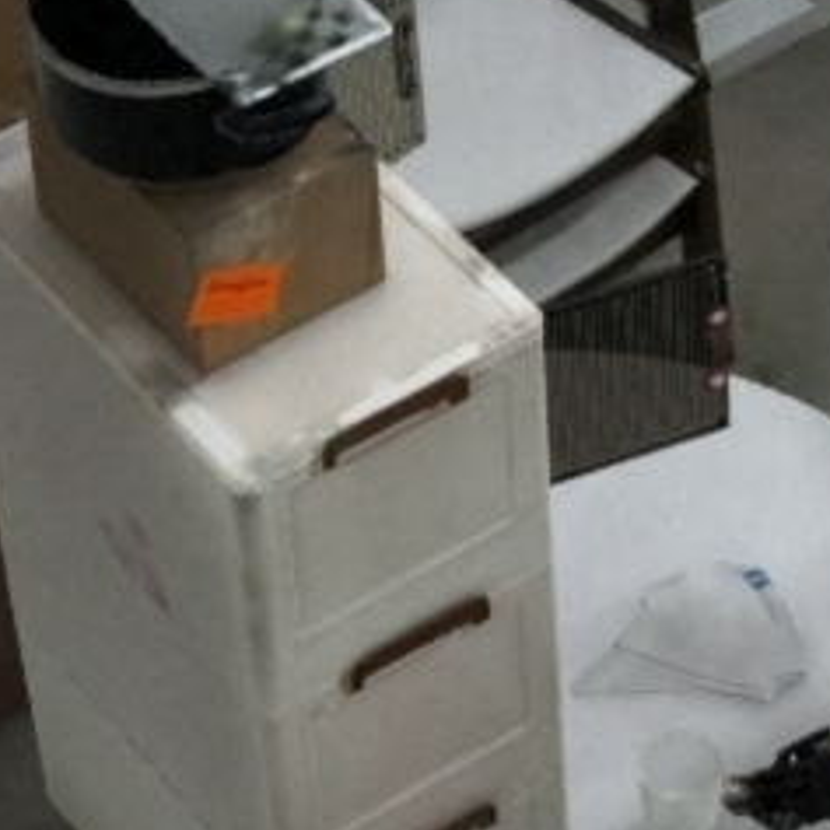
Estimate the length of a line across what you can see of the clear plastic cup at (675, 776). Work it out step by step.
Actual span ~ 9.5 cm
Opposite edges: (641, 742), (714, 815)
Span in the image = sqrt((714 - 641)**2 + (815 - 742)**2) = 103 px
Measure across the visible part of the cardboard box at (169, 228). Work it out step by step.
Actual span ~ 29.9 cm
Opposite edges: (39, 211), (384, 258)
Span in the image = sqrt((384 - 39)**2 + (258 - 211)**2) = 348 px
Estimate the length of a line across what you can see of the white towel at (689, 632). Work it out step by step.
Actual span ~ 11.7 cm
Opposite edges: (687, 689), (692, 568)
Span in the image = sqrt((692 - 687)**2 + (689 - 568)**2) = 121 px
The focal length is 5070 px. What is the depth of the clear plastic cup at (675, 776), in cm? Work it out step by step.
Depth = focal length * actual span / span in the image = 5070 * 9.5 / 103 = 467.6 cm
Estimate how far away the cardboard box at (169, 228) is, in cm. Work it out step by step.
Depth = focal length * actual span / span in the image = 5070 * 29.9 / 348 = 435.6 cm
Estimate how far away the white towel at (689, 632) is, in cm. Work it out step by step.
Depth = focal length * actual span / span in the image = 5070 * 11.7 / 121 = 490.2 cm
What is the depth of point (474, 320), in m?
4.068
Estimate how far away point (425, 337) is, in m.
4.060
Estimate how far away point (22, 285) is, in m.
4.183
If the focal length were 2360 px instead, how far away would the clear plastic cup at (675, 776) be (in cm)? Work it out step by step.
Depth = focal length * actual span / span in the image = 2360 * 9.5 / 103 = 217.7 cm
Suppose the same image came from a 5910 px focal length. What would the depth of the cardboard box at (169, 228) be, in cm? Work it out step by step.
Depth = focal length * actual span / span in the image = 5910 * 29.9 / 348 = 507.8 cm
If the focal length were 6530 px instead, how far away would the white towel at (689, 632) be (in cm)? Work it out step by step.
Depth = focal length * actual span / span in the image = 6530 * 11.7 / 121 = 631.4 cm
